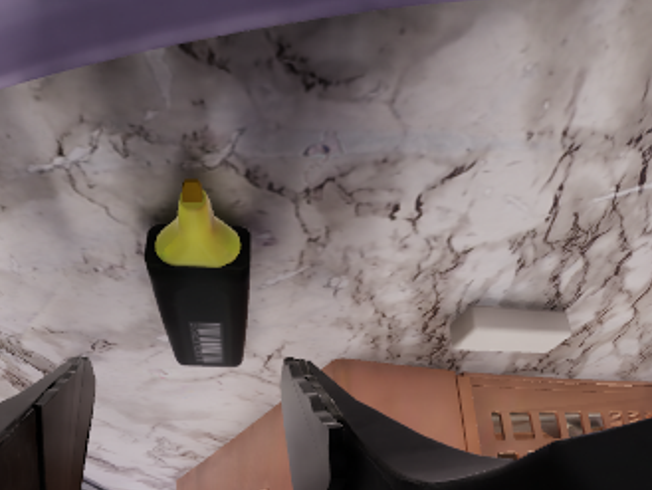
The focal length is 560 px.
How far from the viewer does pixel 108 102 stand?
0.108m

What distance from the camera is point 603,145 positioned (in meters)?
0.131

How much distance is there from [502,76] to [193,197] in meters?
0.073

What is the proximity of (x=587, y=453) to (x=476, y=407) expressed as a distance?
0.225 m

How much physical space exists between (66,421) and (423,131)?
0.103 meters

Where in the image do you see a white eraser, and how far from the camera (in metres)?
(496,328), 0.193 metres

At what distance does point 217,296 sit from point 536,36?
10.4 centimetres

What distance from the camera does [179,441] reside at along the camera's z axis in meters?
0.341

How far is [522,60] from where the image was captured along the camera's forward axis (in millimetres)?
108

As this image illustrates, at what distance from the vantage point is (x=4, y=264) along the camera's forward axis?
15.6 cm

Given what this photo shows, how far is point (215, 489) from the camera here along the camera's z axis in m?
0.351

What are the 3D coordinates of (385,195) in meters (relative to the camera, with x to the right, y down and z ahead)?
(0.015, -0.013, 0.142)

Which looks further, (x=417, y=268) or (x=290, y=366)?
(x=417, y=268)

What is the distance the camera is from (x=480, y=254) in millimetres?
170

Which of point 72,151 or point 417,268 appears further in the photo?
point 417,268

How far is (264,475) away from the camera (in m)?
0.273

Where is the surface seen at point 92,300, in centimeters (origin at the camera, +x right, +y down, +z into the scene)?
(-7.9, 1.9, 17.8)
